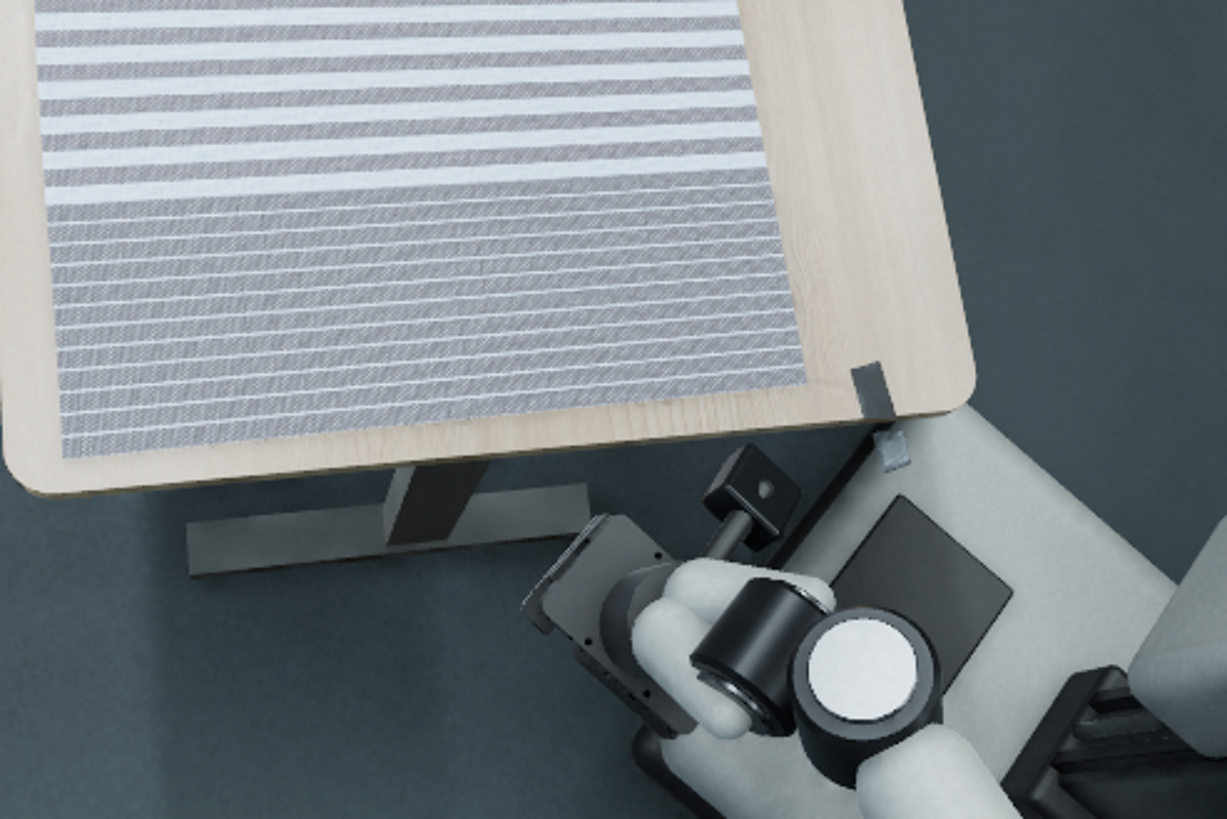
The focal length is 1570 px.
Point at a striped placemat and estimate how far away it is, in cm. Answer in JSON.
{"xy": [372, 237], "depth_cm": 96.4}
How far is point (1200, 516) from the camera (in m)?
1.847
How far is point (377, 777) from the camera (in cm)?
151.0
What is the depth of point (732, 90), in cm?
106.3
